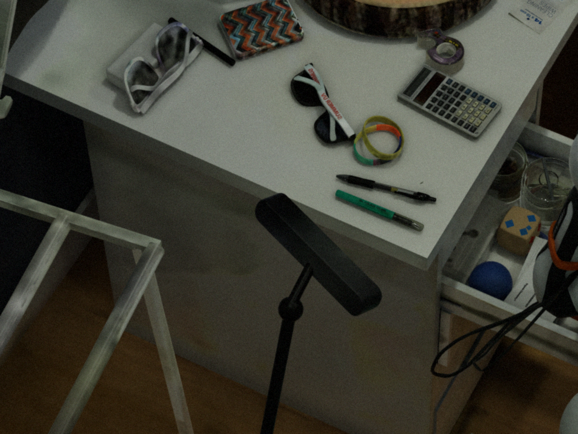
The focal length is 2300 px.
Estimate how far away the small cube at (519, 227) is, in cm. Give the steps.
Real span ≈ 6.8 cm
Endpoints: (508, 250), (529, 210)
Apparent span = sqrt((529 - 508)^2 + (250 - 210)^2) = 45 px
Depth = focal length * real span / apparent span = 2300 * 6.8 / 45 = 347.6 cm
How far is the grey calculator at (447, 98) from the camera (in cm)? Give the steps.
Real span ≈ 13.5 cm
Endpoints: (410, 79), (490, 122)
Apparent span = sqrt((490 - 410)^2 + (122 - 79)^2) = 91 px
Depth = focal length * real span / apparent span = 2300 * 13.5 / 91 = 341.2 cm
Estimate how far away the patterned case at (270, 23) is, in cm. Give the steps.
Real span ≈ 10.8 cm
Endpoints: (226, 38), (296, 15)
Apparent span = sqrt((296 - 226)^2 + (38 - 15)^2) = 74 px
Depth = focal length * real span / apparent span = 2300 * 10.8 / 74 = 335.7 cm
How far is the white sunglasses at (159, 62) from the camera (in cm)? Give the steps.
Real span ≈ 13.5 cm
Endpoints: (128, 96), (190, 29)
Apparent span = sqrt((190 - 128)^2 + (96 - 29)^2) = 91 px
Depth = focal length * real span / apparent span = 2300 * 13.5 / 91 = 341.2 cm
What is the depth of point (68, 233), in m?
3.926
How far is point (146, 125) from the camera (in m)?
3.247
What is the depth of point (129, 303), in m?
2.762
